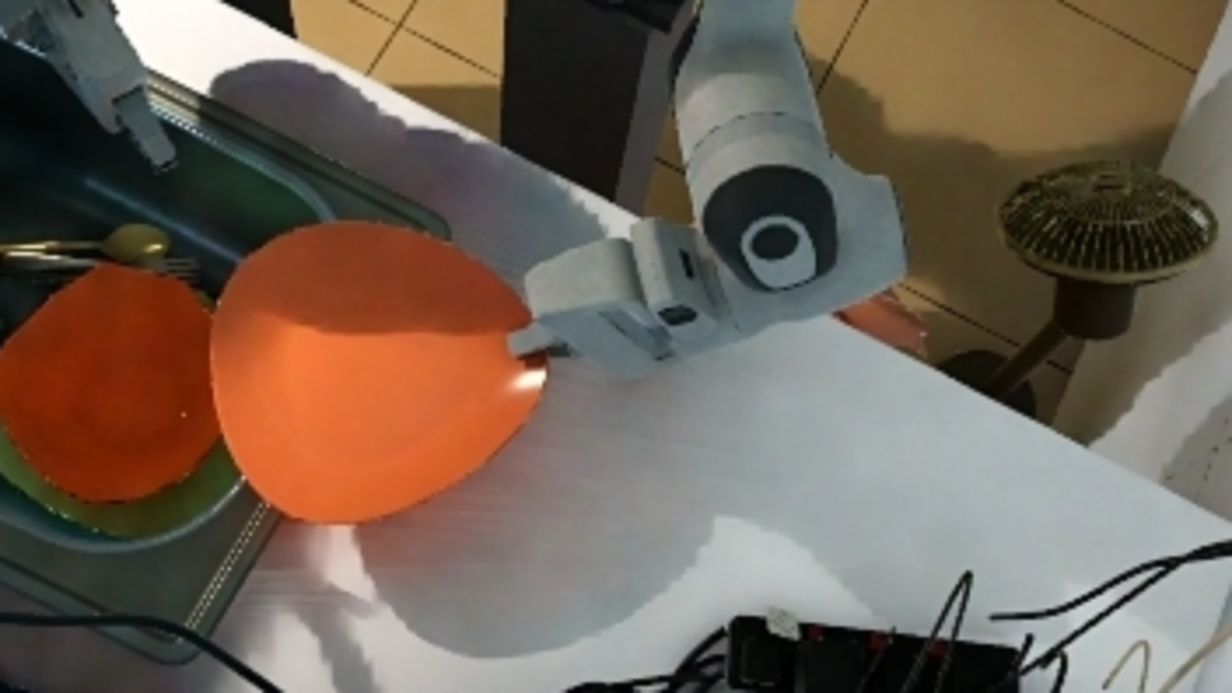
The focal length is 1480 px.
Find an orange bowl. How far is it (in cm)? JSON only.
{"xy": [113, 400], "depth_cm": 128.3}
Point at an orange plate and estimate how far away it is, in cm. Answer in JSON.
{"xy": [323, 411], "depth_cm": 107.7}
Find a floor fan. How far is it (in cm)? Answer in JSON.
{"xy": [1125, 250], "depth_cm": 171.0}
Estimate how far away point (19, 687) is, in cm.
106.5
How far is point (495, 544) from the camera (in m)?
1.155
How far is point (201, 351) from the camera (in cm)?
128.2
